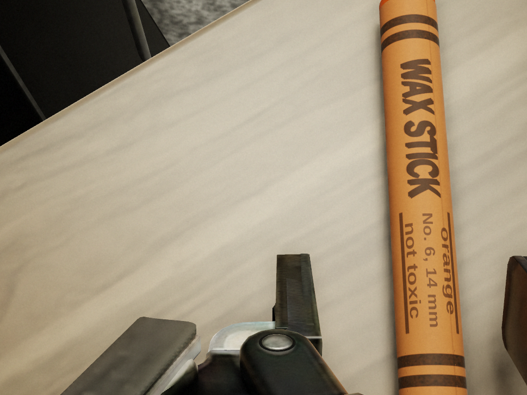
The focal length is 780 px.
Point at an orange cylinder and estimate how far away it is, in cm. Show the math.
Location: (423, 327)
Edge pixels: (390, 227), (453, 222)
Apparent span = √((453 − 390)² + (227 − 222)²) = 63 px
True span ≈ 1.4 cm
Distance from the camera = focal length × true span / apparent span = 780 × 1.4 / 63 = 17.3 cm
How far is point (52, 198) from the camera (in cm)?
20.0
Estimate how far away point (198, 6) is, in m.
1.089
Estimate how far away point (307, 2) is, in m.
0.215
